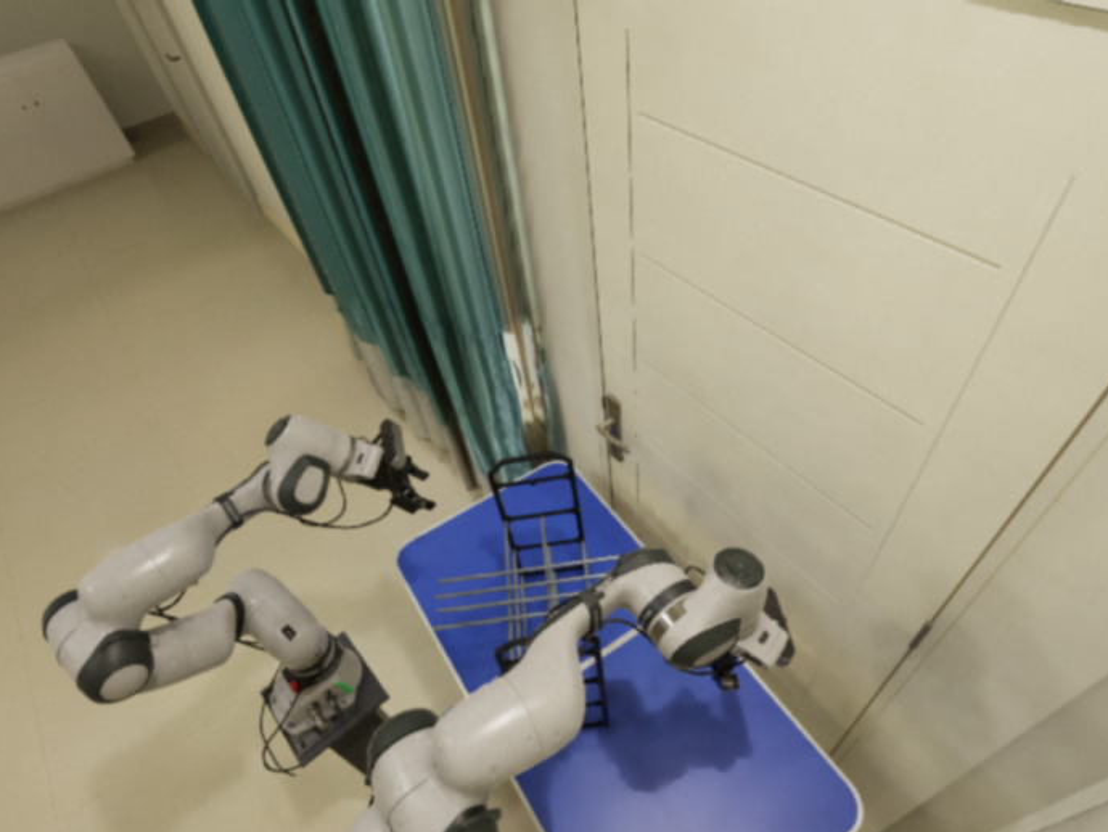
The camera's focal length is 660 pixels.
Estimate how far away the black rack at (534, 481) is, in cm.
152.9
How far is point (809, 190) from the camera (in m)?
0.886
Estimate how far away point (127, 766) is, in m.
2.291
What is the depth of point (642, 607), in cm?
90.4
